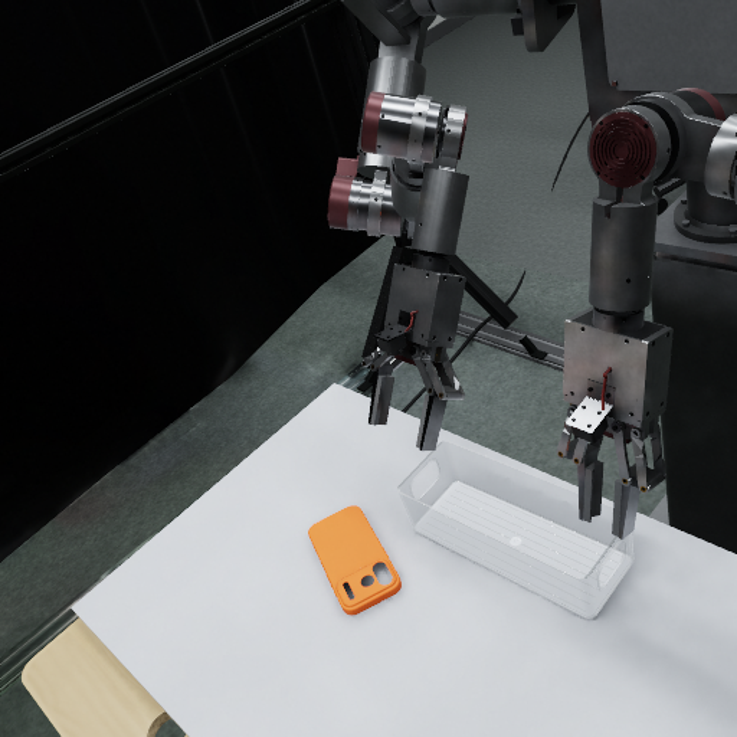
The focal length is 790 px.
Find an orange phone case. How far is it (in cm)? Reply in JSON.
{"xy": [362, 547], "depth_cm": 96.7}
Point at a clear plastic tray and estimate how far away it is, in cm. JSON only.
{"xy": [472, 521], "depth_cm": 96.0}
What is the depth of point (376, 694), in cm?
82.2
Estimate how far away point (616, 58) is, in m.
0.903
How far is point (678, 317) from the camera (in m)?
1.071
